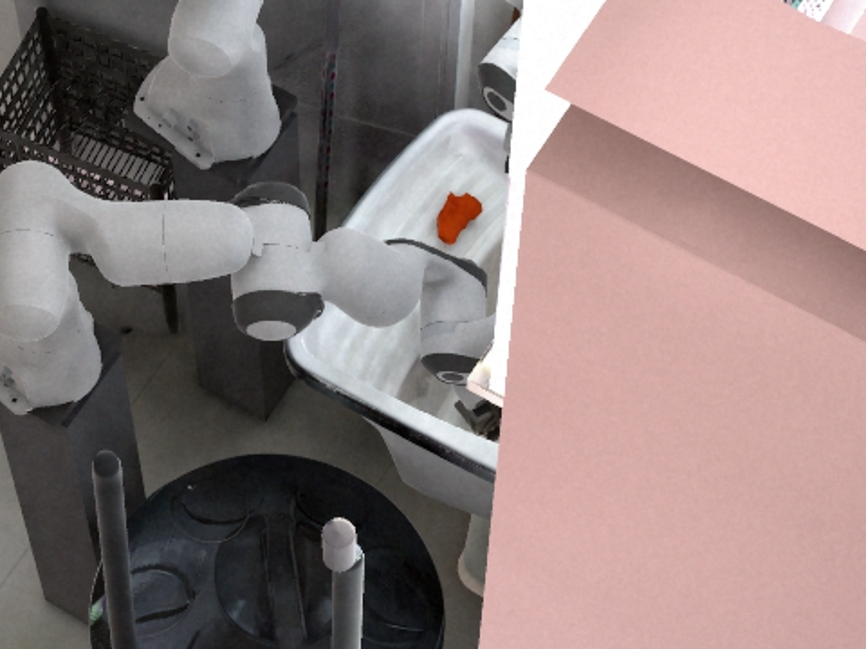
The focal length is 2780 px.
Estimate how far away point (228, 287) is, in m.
4.51
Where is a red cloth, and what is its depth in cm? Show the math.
Pixel: (464, 210)
Edge pixels: (438, 232), (470, 196)
Size in pixels = √((470 - 438)² + (232 - 196)²) = 48 px
True size ≈ 7.4 cm
Depth = focal length · true size / size in pixels = 2780 · 7.4 / 48 = 428.6 cm
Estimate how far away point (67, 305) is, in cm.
374.0
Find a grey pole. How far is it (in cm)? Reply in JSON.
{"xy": [340, 541], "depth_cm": 297.4}
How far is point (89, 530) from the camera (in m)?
4.29
